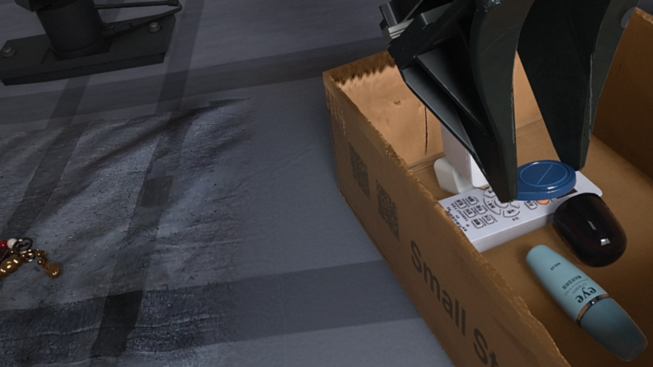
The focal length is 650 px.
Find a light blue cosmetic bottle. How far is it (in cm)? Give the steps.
Position in the image: (550, 264)
Endpoints: (550, 295), (578, 268)
Size in pixels = √((578 - 550)² + (295 - 268)²) = 39 px
Physical size ≈ 2.4 cm
Distance from the camera = focal length × physical size / size in pixels = 650 × 2.4 / 39 = 40.0 cm
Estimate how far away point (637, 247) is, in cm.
43.8
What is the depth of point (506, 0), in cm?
20.4
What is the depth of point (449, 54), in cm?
27.9
